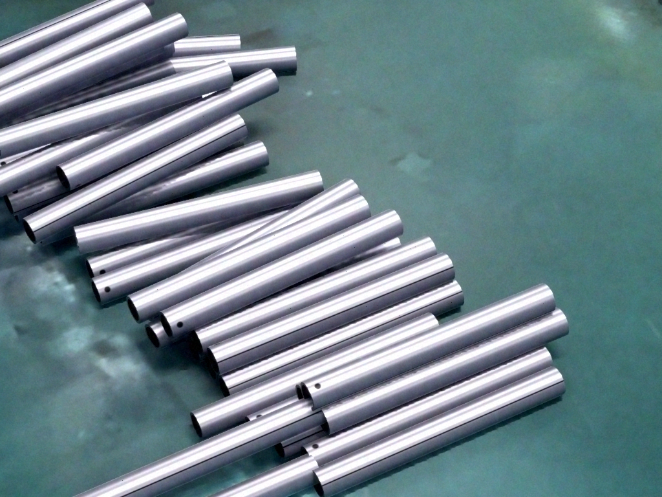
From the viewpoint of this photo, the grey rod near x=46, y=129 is 1.070m away.
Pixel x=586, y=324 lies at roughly 1.040m from the camera.
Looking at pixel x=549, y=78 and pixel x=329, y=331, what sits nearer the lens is pixel x=329, y=331.
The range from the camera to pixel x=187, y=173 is 1.110m.
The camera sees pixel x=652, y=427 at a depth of 0.988m.
